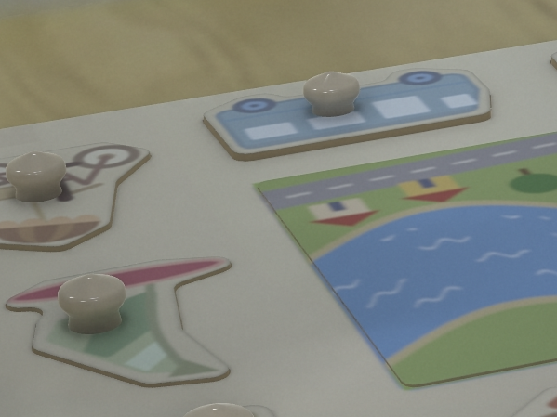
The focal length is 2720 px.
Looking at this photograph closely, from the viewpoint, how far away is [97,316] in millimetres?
507

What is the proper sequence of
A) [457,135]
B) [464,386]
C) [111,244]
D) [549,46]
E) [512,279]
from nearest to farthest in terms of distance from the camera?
[464,386] < [512,279] < [111,244] < [457,135] < [549,46]

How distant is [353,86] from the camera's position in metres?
0.606

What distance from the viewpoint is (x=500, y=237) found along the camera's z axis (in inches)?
21.14

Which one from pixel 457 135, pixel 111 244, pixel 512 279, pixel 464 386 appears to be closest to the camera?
pixel 464 386

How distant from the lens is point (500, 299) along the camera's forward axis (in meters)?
0.509

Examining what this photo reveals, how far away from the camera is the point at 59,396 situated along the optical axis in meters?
0.486

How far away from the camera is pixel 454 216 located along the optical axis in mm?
549

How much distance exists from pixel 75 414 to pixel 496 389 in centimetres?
7.4

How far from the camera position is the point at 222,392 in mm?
482

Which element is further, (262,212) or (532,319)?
(262,212)

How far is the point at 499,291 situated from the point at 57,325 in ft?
0.275

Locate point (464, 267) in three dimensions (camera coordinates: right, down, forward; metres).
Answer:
(0.036, 0.011, 0.525)

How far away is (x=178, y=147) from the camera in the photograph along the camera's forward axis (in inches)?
23.69

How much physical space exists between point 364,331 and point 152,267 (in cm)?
5.5

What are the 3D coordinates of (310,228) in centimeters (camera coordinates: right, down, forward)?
(0.6, 0.4, 54.9)

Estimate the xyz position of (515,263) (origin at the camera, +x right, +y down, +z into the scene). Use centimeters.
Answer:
(4.6, 1.1, 52.4)

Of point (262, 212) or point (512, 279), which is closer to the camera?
point (512, 279)

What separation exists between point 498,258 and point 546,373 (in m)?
0.052

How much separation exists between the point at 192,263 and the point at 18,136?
9.4cm

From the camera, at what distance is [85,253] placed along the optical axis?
548 mm

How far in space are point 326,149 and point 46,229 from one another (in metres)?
0.070

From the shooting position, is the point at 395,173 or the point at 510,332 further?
the point at 395,173
